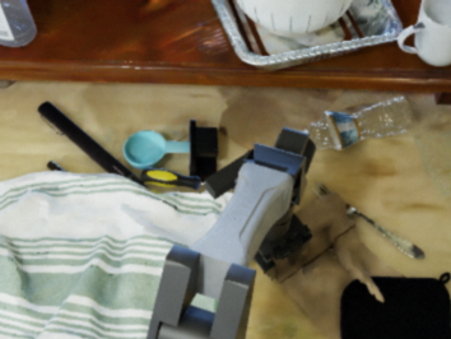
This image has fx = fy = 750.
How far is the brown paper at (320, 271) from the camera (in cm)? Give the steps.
Physical size ~ 14.5 cm
Opposite edges: (291, 296), (360, 239)
Size in the image = sqrt((360 - 291)**2 + (296 - 239)**2) = 89 px
Distance from the camera = focal length * physical size / size in the image = 750 * 14.5 / 89 = 122.2 cm
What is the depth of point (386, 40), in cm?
115.0
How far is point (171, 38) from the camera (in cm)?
122.5
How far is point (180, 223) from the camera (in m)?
1.205
